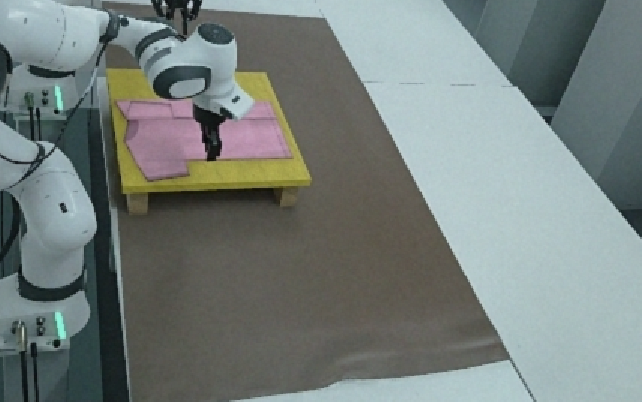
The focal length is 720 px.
Find how much deeper pixel [105, 366] is than the board at [137, 188] in this image. Tell me briefly.

Roughly 0.64 metres farther from the camera.

Find how much deeper pixel [252, 227] is than pixel [231, 390] in this image. Tell me briefly.

Roughly 0.35 metres farther from the camera.

Find how much deeper pixel [282, 101] is than pixel [219, 333] in this image. Tell me briefly.

Roughly 0.71 metres farther from the camera.

please estimate depth for pixel [146, 377]
Tell me briefly.

1.39 metres.

